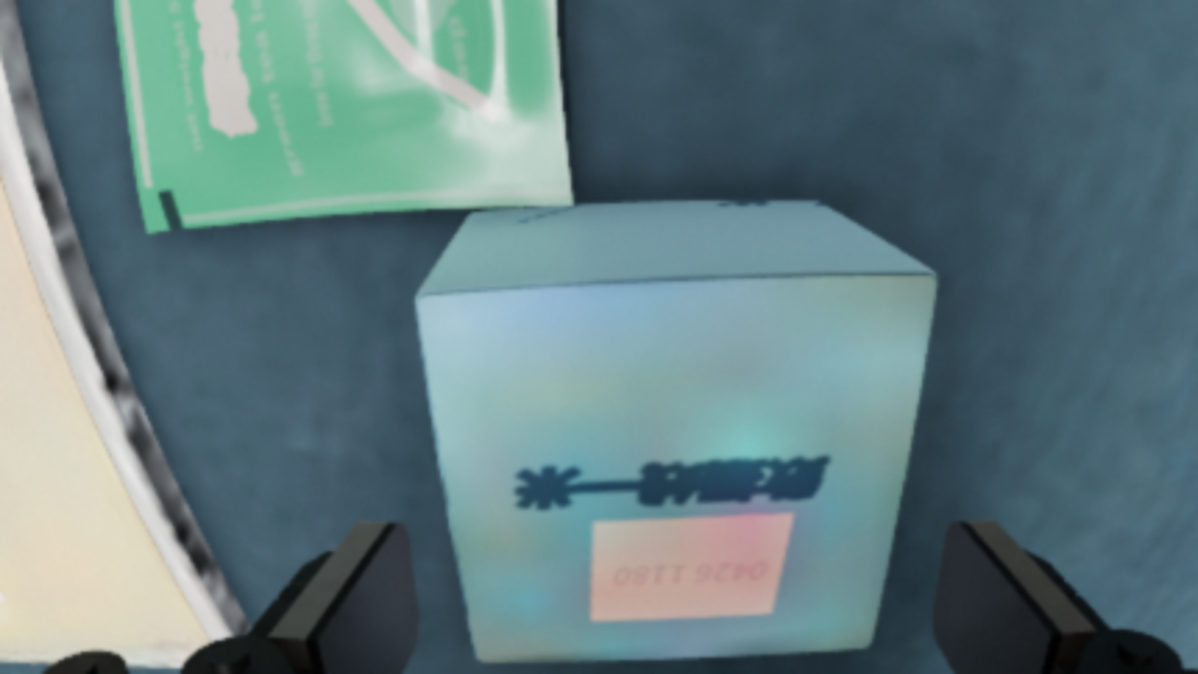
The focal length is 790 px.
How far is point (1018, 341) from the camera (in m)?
0.176
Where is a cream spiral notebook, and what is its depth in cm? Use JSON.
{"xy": [4, 402], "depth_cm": 16.7}
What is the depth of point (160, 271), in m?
0.162
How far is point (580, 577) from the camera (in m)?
0.131
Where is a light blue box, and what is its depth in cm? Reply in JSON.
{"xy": [575, 360], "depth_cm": 11.0}
